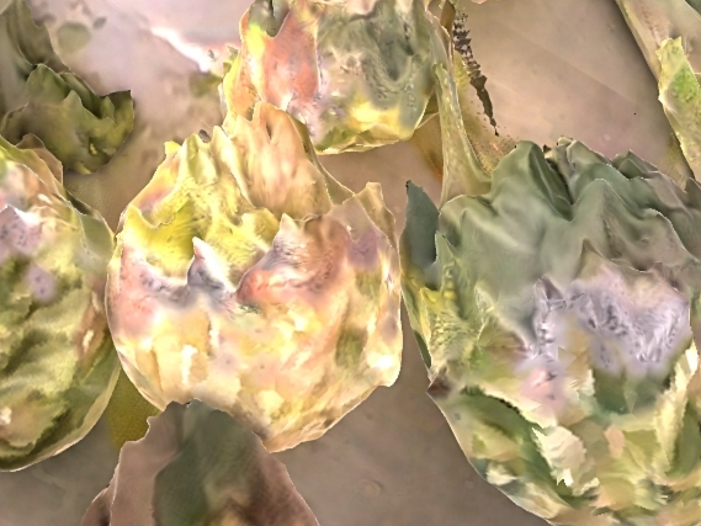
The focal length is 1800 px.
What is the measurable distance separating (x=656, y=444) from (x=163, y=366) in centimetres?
28.7

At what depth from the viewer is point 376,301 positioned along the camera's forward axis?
40.97 inches

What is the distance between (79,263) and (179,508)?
0.16m

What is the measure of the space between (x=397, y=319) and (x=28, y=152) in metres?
0.25

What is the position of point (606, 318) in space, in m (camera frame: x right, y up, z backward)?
(0.144, -0.031, -1.010)

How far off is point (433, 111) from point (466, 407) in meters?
0.21

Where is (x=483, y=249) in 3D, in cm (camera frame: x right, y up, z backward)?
(7.8, 0.8, -105.6)

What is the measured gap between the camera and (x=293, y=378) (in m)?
1.02

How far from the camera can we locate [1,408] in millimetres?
1054

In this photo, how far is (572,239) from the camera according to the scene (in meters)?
1.04

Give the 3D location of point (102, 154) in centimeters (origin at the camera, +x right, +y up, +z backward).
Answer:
(-16.6, 7.3, -121.0)

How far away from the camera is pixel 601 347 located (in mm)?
1019

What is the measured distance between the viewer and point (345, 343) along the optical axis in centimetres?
103.6

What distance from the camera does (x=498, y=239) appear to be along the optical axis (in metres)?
1.05

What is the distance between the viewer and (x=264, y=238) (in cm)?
104.9

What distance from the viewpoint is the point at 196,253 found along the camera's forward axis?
3.388 ft

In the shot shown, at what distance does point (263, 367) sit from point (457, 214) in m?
0.15
